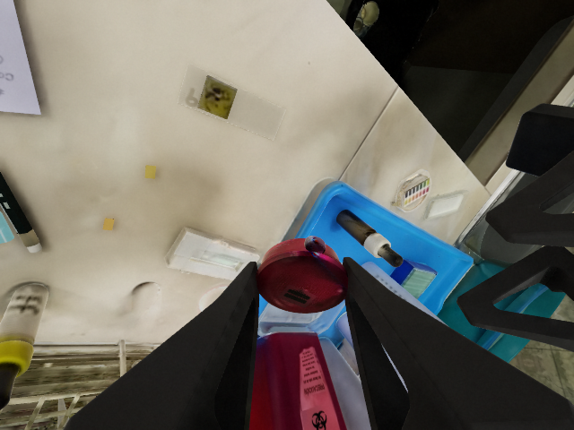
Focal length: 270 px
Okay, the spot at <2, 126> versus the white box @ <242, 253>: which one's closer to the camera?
The spot at <2, 126>
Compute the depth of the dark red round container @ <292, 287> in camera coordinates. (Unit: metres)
0.107 meters
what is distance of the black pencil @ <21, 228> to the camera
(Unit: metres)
0.164 meters
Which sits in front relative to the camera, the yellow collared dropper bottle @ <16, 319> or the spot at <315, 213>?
The yellow collared dropper bottle @ <16, 319>
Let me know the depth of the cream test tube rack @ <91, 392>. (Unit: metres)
0.200 meters
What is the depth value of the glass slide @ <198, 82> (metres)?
0.175 meters
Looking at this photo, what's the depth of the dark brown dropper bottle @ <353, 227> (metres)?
0.272 meters
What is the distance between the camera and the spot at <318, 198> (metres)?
0.253 meters
